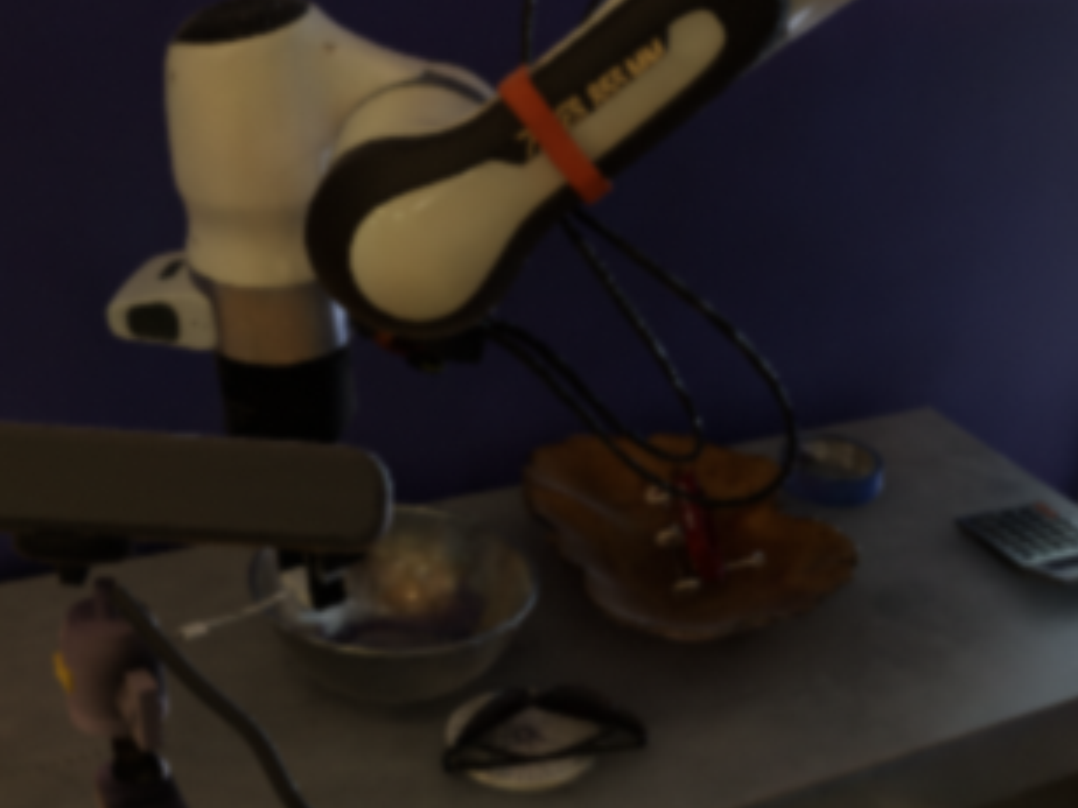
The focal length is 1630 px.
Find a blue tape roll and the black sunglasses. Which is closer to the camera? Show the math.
Blue tape roll: pixel (834, 452), depth ~ 150.1 cm
Black sunglasses: pixel (586, 708), depth ~ 110.9 cm
Compare the depths: 110.9 < 150.1
Closer: black sunglasses
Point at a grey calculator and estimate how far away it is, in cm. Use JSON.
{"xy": [1013, 543], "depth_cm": 138.5}
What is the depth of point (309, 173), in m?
0.831
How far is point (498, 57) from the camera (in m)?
1.201
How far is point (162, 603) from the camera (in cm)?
119.5
